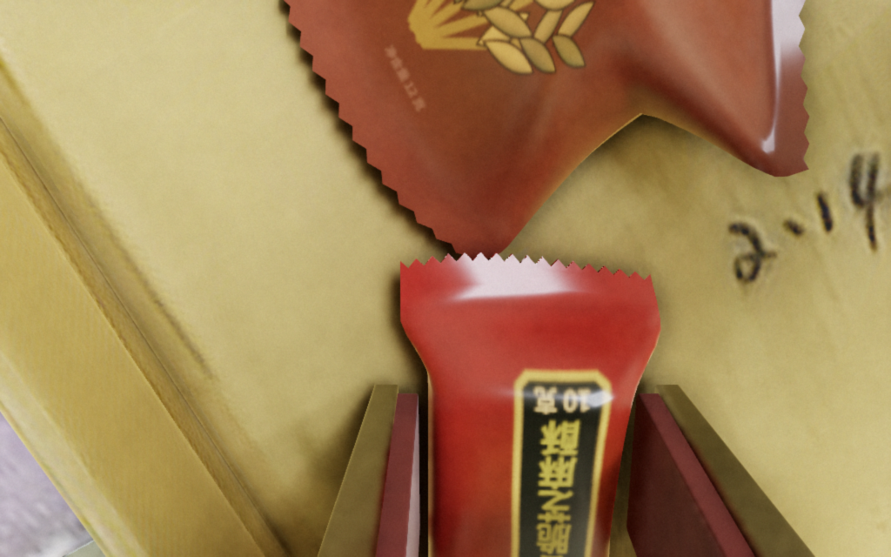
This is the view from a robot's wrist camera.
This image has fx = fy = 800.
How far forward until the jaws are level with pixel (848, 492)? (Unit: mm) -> 10 mm
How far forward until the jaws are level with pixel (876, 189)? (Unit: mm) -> 12 mm
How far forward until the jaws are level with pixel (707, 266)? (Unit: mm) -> 10 mm
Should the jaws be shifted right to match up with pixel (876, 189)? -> yes
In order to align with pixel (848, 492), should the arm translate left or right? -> right
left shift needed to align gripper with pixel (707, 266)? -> no
